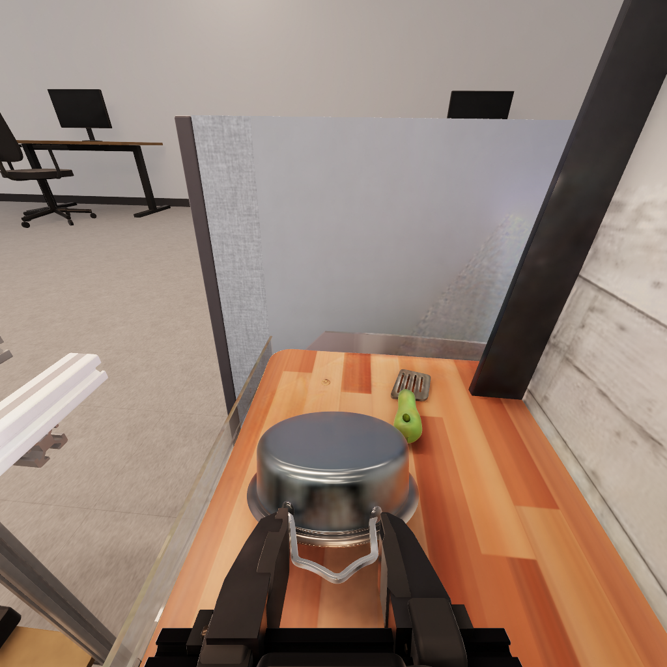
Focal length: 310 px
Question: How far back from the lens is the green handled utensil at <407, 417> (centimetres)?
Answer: 23.0 cm

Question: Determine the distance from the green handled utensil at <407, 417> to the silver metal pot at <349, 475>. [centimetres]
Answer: 10.1 cm

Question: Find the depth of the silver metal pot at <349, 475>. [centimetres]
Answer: 14.1 cm

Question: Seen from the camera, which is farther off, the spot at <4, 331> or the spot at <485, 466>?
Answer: The spot at <4, 331>

